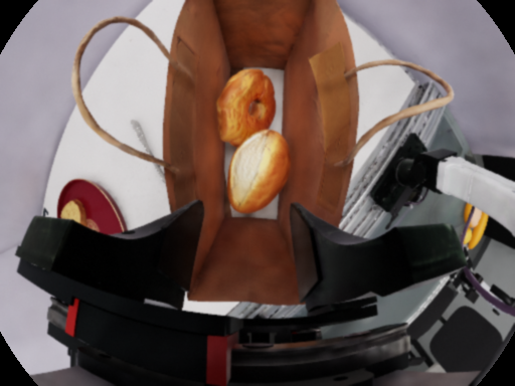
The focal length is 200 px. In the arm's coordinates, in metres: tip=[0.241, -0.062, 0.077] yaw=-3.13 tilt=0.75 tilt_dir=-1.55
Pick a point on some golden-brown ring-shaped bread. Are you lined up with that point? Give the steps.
Golden-brown ring-shaped bread: at (236, 107)
Where the gripper would land, going straight down: (251, 176)
Gap right in the image ≈ -0.023 m
Gap up in the image ≈ 0.103 m
Image right, in the arm's axes = (cos(yaw), sin(yaw)) = (cos(-3.13), sin(-3.13)) = (-1.000, -0.012)
Image up, in the arm's axes = (-sin(yaw), cos(yaw)) = (0.012, -1.000)
Move = gap right × image right + gap up × image up = -0.023 × (-1.000, -0.012) + 0.103 × (0.012, -1.000) = (0.024, -0.103) m
Goal = tip + move = (0.241, -0.062) + (0.024, -0.103) = (0.265, -0.165) m
Distance to move = √(0.024² + (-0.103)²) = 0.106 m
Lined up (within 0.02 m)? 0.106 ≥ 0.02, so no
